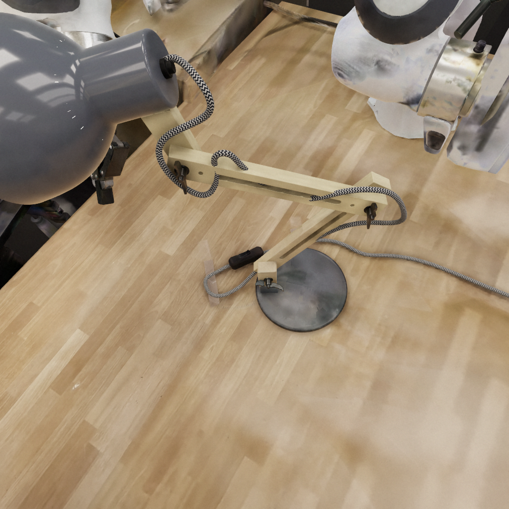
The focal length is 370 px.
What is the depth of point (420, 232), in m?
0.653
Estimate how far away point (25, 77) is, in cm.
25.6
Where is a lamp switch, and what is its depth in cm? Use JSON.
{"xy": [256, 251], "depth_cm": 63.9}
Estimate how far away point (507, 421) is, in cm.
50.4
